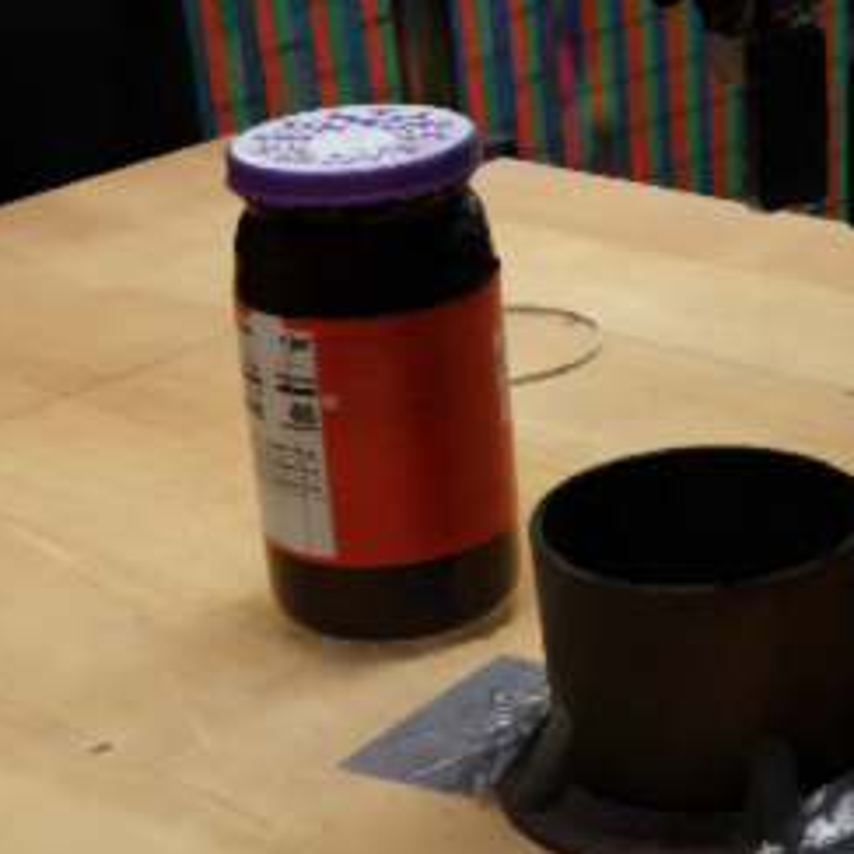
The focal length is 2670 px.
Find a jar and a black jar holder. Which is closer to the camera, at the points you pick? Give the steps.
Jar: pixel (425, 456), depth ≈ 69.1 cm
Black jar holder: pixel (740, 701), depth ≈ 59.2 cm
Compare the depths: 59.2 < 69.1
Answer: black jar holder
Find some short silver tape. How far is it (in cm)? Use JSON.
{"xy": [474, 740], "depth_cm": 66.5}
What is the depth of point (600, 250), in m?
1.02
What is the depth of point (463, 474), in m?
0.70
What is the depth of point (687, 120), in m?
1.81
